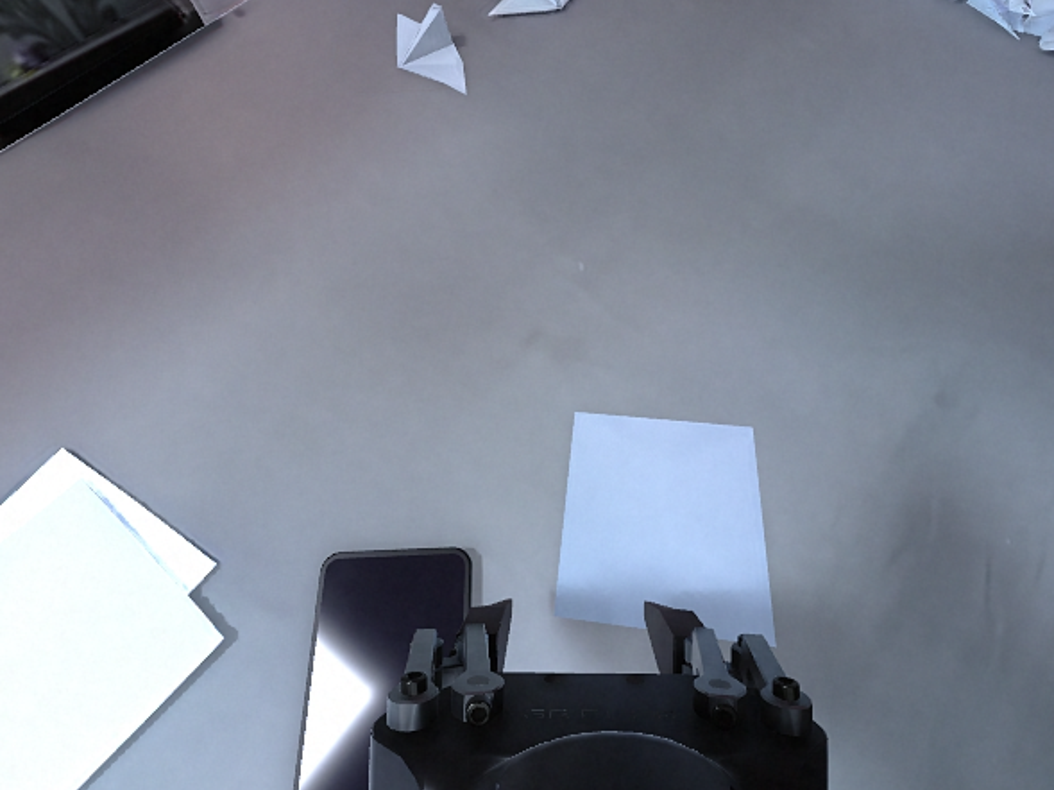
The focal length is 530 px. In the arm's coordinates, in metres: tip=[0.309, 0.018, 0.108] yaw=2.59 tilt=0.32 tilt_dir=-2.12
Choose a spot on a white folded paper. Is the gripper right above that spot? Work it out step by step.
White folded paper: at (416, 42)
Going straight down, the gripper lands at: (575, 607)
Offset right in the image ~ -0.118 m
Offset up in the image ~ 0.369 m
Image right, in the arm's axes = (cos(yaw), sin(yaw)) = (cos(2.59), sin(2.59)) = (-0.852, 0.524)
Image up, in the arm's axes = (-sin(yaw), cos(yaw)) = (-0.524, -0.852)
Move = offset right * image right + offset up * image up = -0.118 * (-0.852, 0.524) + 0.369 * (-0.524, -0.852) = (-0.093, -0.376) m
Target = tip + move = (0.309, 0.018) + (-0.093, -0.376) = (0.216, -0.358) m
Distance to move = sqrt((-0.093)**2 + (-0.376)**2) = 0.387 m
Lined up (within 0.02 m)? 0.387 >= 0.02, so no
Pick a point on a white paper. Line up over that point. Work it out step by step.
White paper: at (646, 534)
Going straight down, the gripper lands at: (575, 607)
Offset right in the image ~ 0.035 m
Offset up in the image ~ 0.035 m
Image right, in the arm's axes = (cos(yaw), sin(yaw)) = (cos(2.59), sin(2.59)) = (-0.852, 0.524)
Image up, in the arm's axes = (-sin(yaw), cos(yaw)) = (-0.524, -0.852)
Move = offset right * image right + offset up * image up = 0.035 * (-0.852, 0.524) + 0.035 * (-0.524, -0.852) = (-0.048, -0.011) m
Target = tip + move = (0.309, 0.018) + (-0.048, -0.011) = (0.261, 0.007) m
Distance to move = sqrt((-0.048)**2 + (-0.011)**2) = 0.049 m
Lined up already (within 0.02 m)? 0.049 >= 0.02, so no
